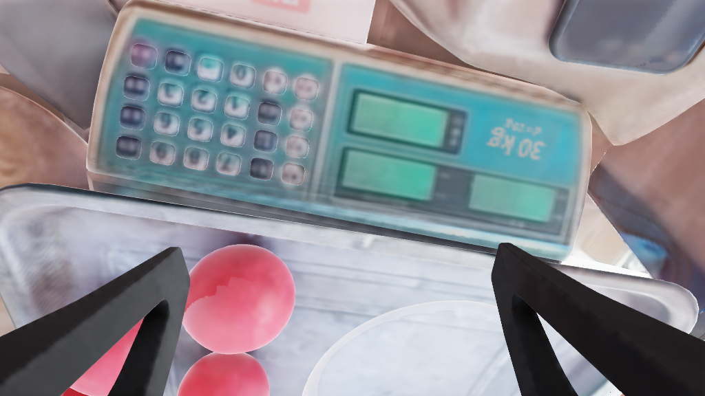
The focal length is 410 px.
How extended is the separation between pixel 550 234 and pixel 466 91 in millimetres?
106

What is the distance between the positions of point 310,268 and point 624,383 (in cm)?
18.1

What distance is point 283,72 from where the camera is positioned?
0.750ft

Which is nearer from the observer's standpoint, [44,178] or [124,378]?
[124,378]

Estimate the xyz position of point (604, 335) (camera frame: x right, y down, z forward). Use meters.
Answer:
(0.044, 0.024, 0.071)

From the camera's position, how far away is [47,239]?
21.7 centimetres

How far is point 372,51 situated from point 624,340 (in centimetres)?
21.0

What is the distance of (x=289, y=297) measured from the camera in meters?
0.201

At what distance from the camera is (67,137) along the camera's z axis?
28.4 centimetres

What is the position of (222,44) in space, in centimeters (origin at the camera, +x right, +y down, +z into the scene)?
(-7.2, -8.5, 22.3)

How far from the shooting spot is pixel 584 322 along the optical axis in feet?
0.251

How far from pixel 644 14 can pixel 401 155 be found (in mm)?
134

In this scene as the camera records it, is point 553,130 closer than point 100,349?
No

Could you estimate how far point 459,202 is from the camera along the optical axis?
0.249m

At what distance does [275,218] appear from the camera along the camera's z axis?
24.4 centimetres

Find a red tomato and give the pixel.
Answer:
[228, 291]

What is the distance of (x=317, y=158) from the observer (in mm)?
237

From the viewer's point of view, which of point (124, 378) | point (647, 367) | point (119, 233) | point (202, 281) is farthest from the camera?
point (119, 233)
